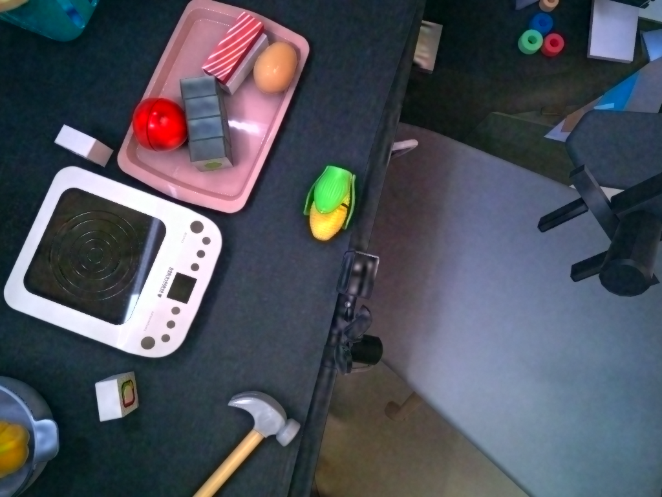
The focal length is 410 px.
what is distance of the red tomato at column 171, row 129 to the camera

The camera is 0.407 m from the red tomato at column 171, row 129.

How far is the white stove at column 134, row 238 from where the picture was taken?

Around 0.411 m.

what is distance of the small white block at column 99, row 149 to the camera

It's 0.429 m away.

quick q: pixel column 521, row 37 farther from cam than pixel column 631, row 236? Write 1 for yes and 0 for no.

1

What's the depth of pixel column 300, row 448 in this frame?

That's 0.431 m.

Range to pixel column 136, row 474?

It's 0.423 m away.

how far apart the small white block at column 99, row 149 and the white stove at column 134, row 238

Looks like 0.106 m.

